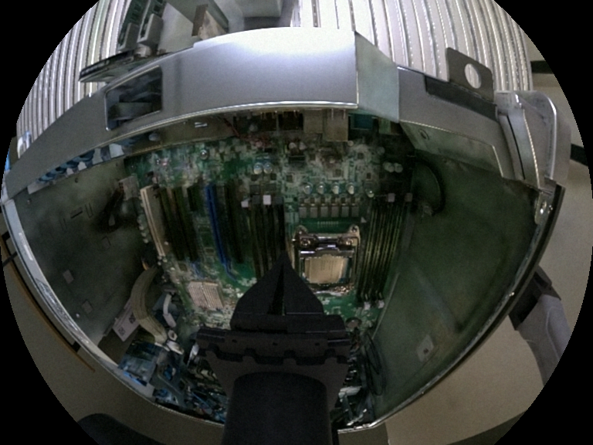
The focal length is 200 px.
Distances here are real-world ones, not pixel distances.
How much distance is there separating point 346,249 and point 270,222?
8.7 cm

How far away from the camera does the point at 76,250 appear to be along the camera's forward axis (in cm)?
11.3

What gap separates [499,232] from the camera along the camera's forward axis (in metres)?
0.081

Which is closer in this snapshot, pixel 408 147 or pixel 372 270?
pixel 408 147

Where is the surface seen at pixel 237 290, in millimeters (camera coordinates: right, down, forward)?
(-78, 90, 252)

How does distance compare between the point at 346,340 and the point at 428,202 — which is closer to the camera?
the point at 346,340

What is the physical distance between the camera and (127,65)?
83 mm

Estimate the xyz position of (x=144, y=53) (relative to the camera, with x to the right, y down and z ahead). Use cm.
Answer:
(-11.5, -12.7, 8.6)

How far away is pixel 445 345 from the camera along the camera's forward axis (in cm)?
11.7

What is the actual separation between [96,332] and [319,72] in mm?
269

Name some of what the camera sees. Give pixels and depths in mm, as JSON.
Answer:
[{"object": "silver cpu", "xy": [337, 273], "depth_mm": 228}]

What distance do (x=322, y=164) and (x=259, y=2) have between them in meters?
0.170

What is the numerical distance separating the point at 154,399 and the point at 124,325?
0.227 m

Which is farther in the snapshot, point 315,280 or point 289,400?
point 315,280

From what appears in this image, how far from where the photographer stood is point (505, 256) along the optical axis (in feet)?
0.243

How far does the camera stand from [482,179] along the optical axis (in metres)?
0.093

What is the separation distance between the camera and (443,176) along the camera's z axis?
13.8cm

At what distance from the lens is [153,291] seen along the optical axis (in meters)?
0.233
